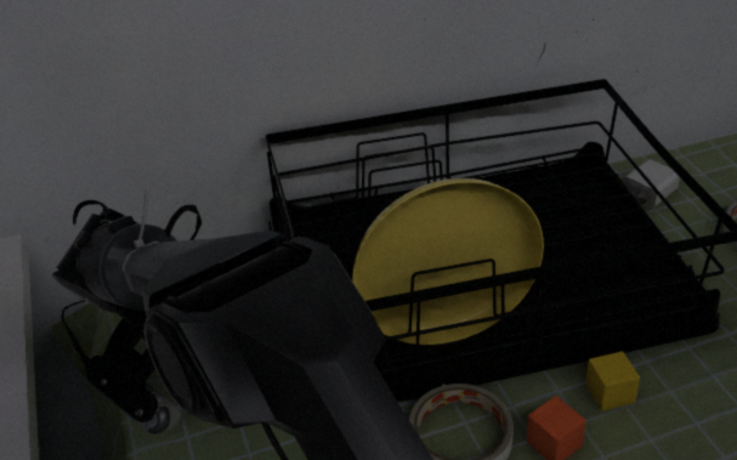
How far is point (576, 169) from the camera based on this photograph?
1119 millimetres

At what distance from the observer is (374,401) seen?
417mm

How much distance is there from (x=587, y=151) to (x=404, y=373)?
406 mm

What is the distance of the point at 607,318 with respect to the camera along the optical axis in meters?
0.919

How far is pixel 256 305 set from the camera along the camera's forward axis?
448 mm

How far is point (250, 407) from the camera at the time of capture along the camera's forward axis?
43.2 cm

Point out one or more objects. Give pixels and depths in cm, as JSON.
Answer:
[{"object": "black dish rack", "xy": [465, 107], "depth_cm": 103.8}, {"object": "yellow block", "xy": [612, 369], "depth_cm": 83.8}, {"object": "orange block", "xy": [553, 441], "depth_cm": 78.8}]

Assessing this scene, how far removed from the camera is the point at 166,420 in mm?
764

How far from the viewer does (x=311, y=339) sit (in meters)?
0.427

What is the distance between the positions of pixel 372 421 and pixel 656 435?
49.2 cm

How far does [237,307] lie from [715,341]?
0.614 metres

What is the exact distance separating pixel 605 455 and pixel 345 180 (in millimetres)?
440

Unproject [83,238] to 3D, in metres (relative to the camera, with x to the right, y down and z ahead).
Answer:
(-0.202, 0.005, 0.660)

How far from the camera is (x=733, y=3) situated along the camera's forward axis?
1.124m

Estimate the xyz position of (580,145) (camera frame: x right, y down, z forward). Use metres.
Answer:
(0.275, -0.110, 1.180)
